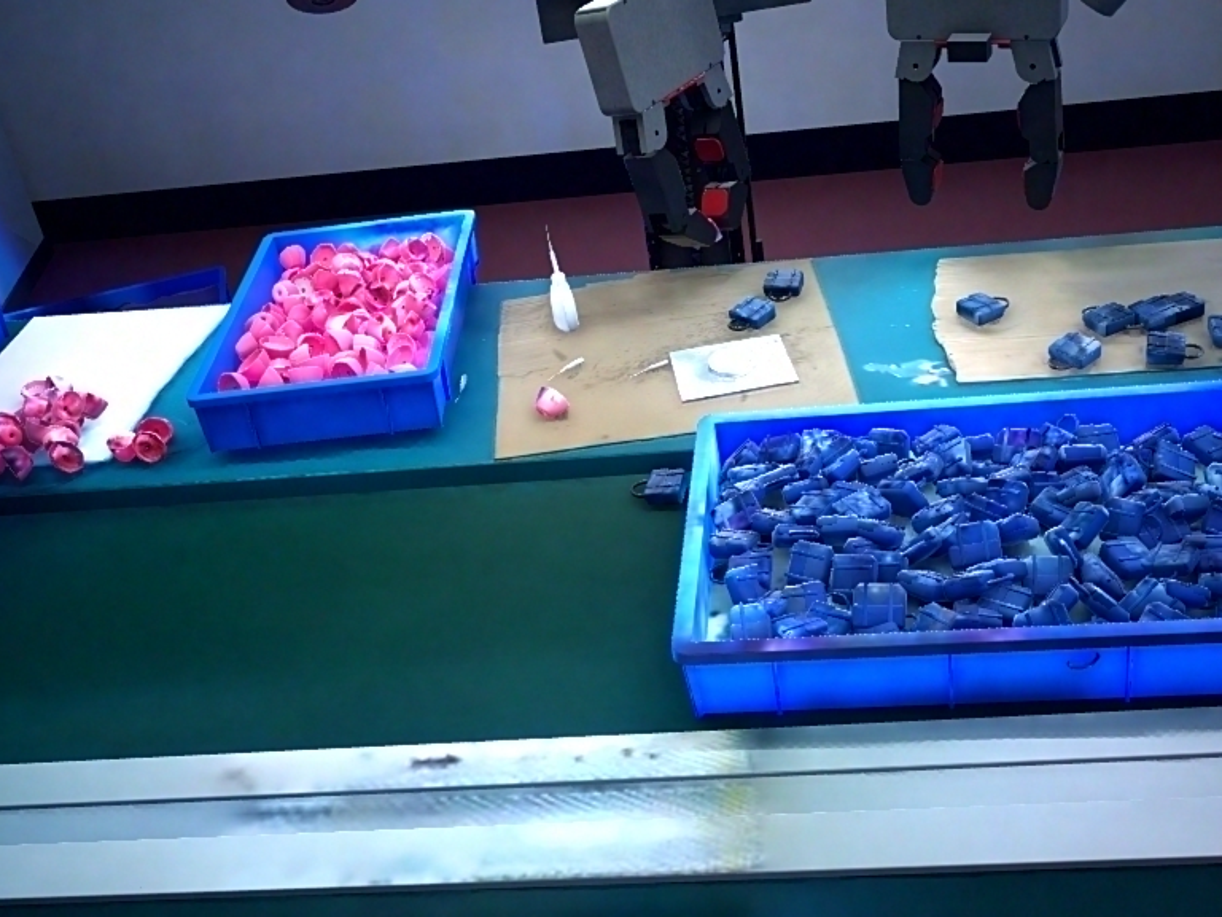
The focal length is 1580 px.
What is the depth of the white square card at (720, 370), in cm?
164.9
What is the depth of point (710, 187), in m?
1.76
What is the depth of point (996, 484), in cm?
134.1
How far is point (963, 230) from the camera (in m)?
3.47
